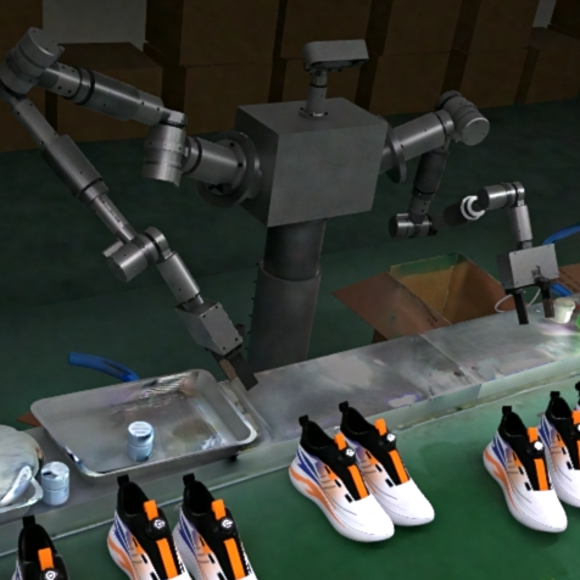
- What distance separates pixel [411, 447] from the steel tray at [184, 425]? (in m) Tell me briefly.
- 0.5 m
- am i right that the steel tray at [184, 425] is further from camera than pixel [217, 556]
- Yep
- Now determine: pixel [172, 453] or pixel [37, 356], which is farther from the camera? Answer in a sentence.
- My answer is pixel [37, 356].
- From where this photo was taken, how far away is pixel [81, 557]? (in m) Tell me briefly.
- 1.5 m.
- Could you estimate how far pixel [318, 206] is from the camera? (in m) Answer in a sentence.
- I'd say 2.1 m.
- Depth check: is pixel [266, 344] in front of pixel [411, 447] from the camera's point of view?
- Nope
